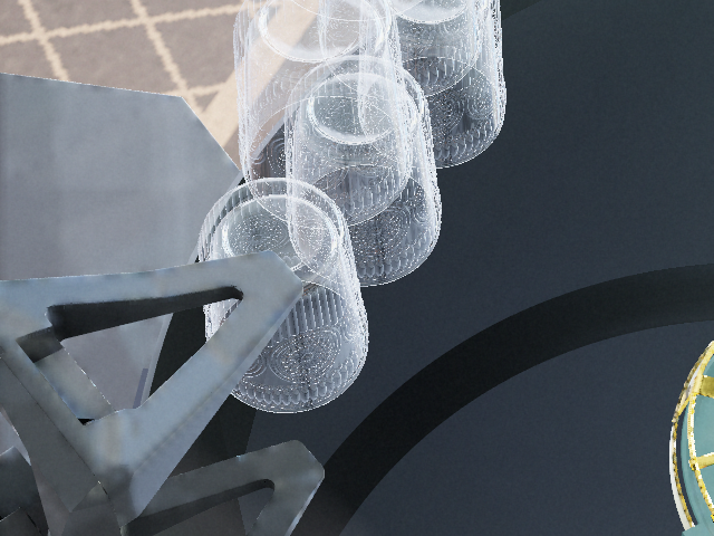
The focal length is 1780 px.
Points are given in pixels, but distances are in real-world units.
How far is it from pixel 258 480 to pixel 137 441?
130 mm

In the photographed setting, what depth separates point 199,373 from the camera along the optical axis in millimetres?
422

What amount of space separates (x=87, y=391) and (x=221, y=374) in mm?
32

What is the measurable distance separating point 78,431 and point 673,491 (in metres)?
0.48

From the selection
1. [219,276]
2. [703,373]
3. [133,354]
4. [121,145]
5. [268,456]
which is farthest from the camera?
[121,145]

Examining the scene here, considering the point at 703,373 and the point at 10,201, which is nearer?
the point at 703,373

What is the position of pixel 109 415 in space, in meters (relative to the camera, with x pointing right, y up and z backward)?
(-0.056, -0.034, -0.406)

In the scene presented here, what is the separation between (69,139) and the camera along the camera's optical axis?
1.20 meters

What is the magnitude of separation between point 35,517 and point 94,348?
0.63m

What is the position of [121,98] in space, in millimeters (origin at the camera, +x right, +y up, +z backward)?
(-162, 116, -1219)

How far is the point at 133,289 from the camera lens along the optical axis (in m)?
0.44

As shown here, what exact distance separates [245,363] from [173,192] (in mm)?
751

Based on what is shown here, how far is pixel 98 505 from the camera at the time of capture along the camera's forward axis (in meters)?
0.40

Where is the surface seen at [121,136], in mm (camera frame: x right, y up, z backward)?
(-159, 88, -1201)

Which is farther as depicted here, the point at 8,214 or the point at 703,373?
the point at 8,214

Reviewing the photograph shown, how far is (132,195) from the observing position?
1173 millimetres

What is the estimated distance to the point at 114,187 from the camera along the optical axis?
117.8 cm

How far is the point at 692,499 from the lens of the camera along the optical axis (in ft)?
2.65

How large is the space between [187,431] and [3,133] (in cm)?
82.6

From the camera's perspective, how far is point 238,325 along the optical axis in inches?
17.11

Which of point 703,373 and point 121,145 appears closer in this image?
point 703,373

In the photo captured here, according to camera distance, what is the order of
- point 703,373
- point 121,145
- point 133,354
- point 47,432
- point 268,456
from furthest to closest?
point 121,145, point 133,354, point 703,373, point 268,456, point 47,432

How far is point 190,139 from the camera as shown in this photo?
3.929ft
